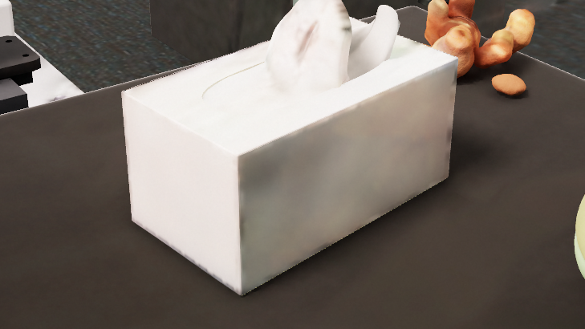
object width the white tissue box at pixel x=197, y=146 (m): 0.15
the white tissue box at pixel x=197, y=146 longest dimension (m): 0.24
